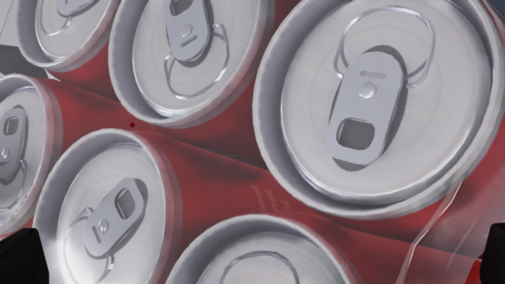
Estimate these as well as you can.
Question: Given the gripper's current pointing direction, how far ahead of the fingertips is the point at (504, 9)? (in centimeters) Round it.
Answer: 16

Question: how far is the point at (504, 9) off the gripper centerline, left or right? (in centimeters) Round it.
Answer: 11 right

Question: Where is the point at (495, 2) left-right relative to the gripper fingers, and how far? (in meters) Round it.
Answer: 0.11 right

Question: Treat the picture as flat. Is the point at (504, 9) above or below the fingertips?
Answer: above

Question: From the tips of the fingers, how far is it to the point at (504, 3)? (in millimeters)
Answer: 194

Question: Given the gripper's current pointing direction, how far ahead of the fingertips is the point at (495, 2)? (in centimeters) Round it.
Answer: 16

